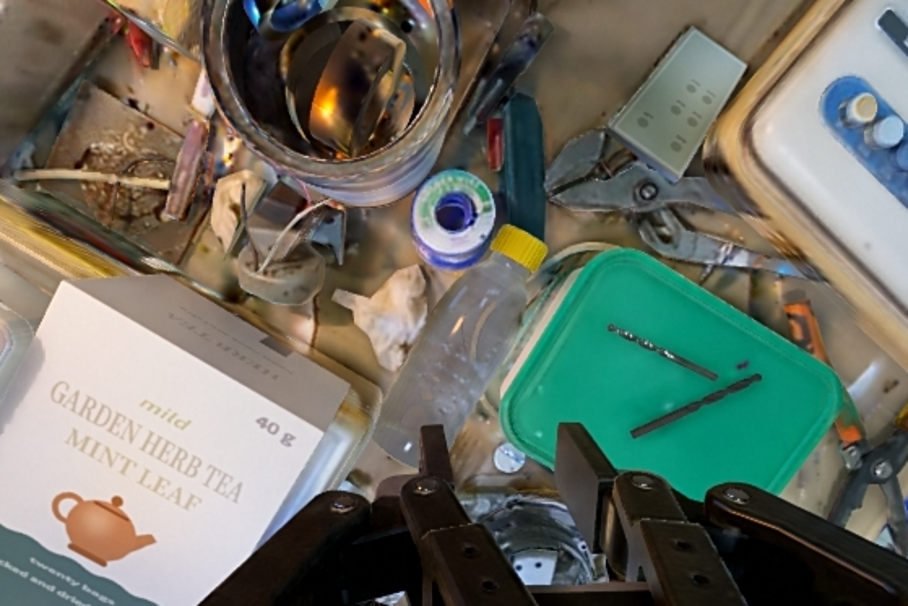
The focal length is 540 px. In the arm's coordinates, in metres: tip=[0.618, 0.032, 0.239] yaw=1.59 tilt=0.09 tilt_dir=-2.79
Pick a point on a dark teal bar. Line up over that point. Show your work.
Dark teal bar: pixel (523, 135)
Spot straight below the gripper: (460, 361)
Gap right in the picture ~ 0.043 m
Gap up in the picture ~ 0.133 m
Picture right, in the arm's axes = (cos(yaw), sin(yaw)) = (cos(1.59), sin(1.59)) = (-0.019, 1.000)
Picture up, in the arm's axes = (-sin(yaw), cos(yaw)) = (-1.000, -0.019)
Move = gap right * picture right + gap up * picture up = 0.043 * (-0.019, 1.000) + 0.133 * (-1.000, -0.019) = (-0.134, 0.040) m
Goal = tip + move = (0.618, 0.032) + (-0.134, 0.040) = (0.484, 0.072) m
Distance to move = sqrt((-0.134)**2 + 0.040**2) = 0.140 m
Lined up already (within 0.02 m)? 0.140 >= 0.02, so no
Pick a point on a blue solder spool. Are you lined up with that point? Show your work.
Blue solder spool: pixel (447, 187)
Spot straight below the gripper: (460, 361)
Gap right in the picture ~ -0.006 m
Gap up in the picture ~ 0.100 m
Picture right, in the arm's axes = (cos(yaw), sin(yaw)) = (cos(1.59), sin(1.59)) = (-0.019, 1.000)
Picture up, in the arm's axes = (-sin(yaw), cos(yaw)) = (-1.000, -0.019)
Move = gap right * picture right + gap up * picture up = -0.006 * (-0.019, 1.000) + 0.100 * (-1.000, -0.019) = (-0.100, -0.008) m
Goal = tip + move = (0.618, 0.032) + (-0.100, -0.008) = (0.518, 0.024) m
Distance to move = sqrt((-0.100)**2 + (-0.008)**2) = 0.100 m
Lined up (within 0.02 m)? 0.100 >= 0.02, so no
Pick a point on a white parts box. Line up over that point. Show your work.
White parts box: pixel (25, 41)
Spot straight below the gripper: (460, 361)
Gap right in the picture ~ -0.230 m
Gap up in the picture ~ 0.175 m
Picture right, in the arm's axes = (cos(yaw), sin(yaw)) = (cos(1.59), sin(1.59)) = (-0.019, 1.000)
Picture up, in the arm's axes = (-sin(yaw), cos(yaw)) = (-1.000, -0.019)
Move = gap right * picture right + gap up * picture up = -0.230 * (-0.019, 1.000) + 0.175 * (-1.000, -0.019) = (-0.171, -0.233) m
Goal = tip + move = (0.618, 0.032) + (-0.171, -0.233) = (0.447, -0.201) m
Distance to move = sqrt((-0.171)**2 + (-0.233)**2) = 0.289 m
Lined up already (within 0.02 m)? 0.289 >= 0.02, so no
